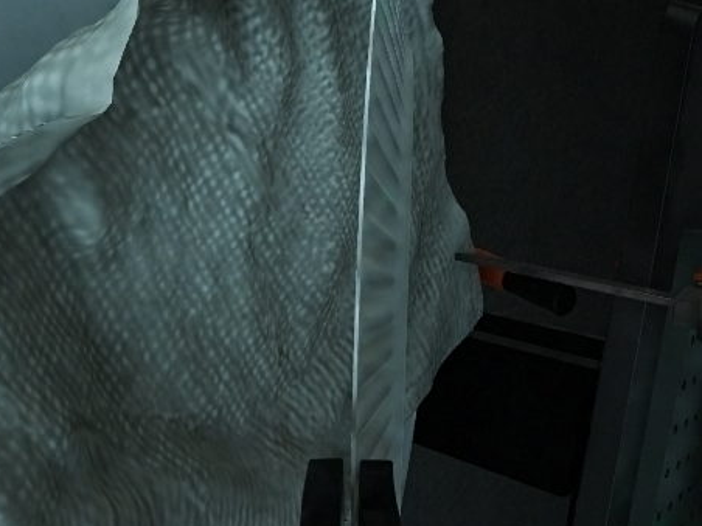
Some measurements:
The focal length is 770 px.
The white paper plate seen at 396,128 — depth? Looks like 7.2 inches.
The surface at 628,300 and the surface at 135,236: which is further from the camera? The surface at 628,300 is farther.
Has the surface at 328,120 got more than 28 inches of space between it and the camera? No
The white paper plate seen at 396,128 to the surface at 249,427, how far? My estimate is 6.5 inches.
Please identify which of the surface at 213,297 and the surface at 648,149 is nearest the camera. It looks like the surface at 213,297 is nearer.
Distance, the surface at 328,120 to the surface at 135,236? Somewhere around 4.0 inches.
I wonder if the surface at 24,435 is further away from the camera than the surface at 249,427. No
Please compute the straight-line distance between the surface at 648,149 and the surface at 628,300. About 3.0 inches.
